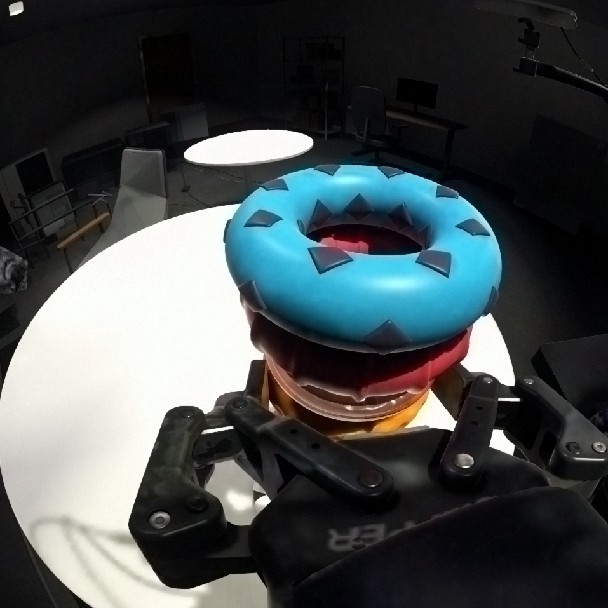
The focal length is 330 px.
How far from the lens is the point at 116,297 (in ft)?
1.87

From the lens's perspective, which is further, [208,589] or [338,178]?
[208,589]

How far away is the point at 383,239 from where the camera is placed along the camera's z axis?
0.14 m

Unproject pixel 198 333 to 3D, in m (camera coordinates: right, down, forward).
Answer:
(-0.168, 0.048, 0.506)

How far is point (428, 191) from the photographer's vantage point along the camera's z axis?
11.4 cm

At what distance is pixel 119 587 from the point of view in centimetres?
22.4

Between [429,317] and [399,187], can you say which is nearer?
[429,317]

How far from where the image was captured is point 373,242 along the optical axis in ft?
0.46

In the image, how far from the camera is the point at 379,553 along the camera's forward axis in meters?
0.04

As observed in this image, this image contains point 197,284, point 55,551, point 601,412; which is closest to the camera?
point 55,551

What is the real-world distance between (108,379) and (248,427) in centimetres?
44.4

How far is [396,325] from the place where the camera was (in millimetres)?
74

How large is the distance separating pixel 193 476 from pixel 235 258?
0.219 ft

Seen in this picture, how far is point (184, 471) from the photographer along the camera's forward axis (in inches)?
3.06

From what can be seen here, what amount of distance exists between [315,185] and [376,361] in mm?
71

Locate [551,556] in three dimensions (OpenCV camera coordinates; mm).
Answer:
(32, 33, 25)

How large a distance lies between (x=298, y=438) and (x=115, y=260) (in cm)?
73.2
